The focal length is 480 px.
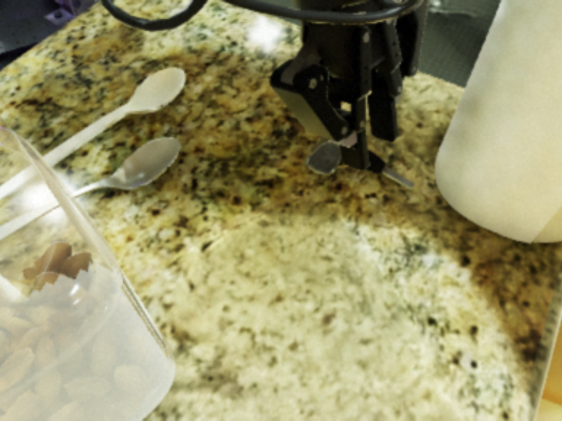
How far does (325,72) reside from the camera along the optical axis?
0.900ft

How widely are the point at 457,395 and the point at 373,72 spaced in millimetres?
224

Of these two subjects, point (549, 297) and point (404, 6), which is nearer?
point (404, 6)

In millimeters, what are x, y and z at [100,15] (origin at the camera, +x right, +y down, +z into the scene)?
(-177, -193, 490)

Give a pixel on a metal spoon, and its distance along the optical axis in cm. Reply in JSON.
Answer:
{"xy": [138, 162], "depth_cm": 37.8}

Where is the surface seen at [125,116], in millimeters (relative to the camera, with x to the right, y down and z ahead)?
(-125, -76, 401)

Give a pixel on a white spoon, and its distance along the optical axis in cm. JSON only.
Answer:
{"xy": [169, 84], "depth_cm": 42.4}

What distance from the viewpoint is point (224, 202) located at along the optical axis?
14.29 inches

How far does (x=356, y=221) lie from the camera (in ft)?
1.16

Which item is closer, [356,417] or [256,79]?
[356,417]

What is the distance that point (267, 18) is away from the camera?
49.0 cm

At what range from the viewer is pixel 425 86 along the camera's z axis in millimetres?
434

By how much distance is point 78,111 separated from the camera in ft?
1.36

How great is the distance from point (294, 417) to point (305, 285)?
0.272 feet

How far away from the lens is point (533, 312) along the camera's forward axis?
0.31 metres

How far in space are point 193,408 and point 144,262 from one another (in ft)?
0.34

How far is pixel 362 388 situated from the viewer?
28.6 centimetres

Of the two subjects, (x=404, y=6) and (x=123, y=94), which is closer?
(x=404, y=6)

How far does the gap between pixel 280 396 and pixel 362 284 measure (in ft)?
0.30
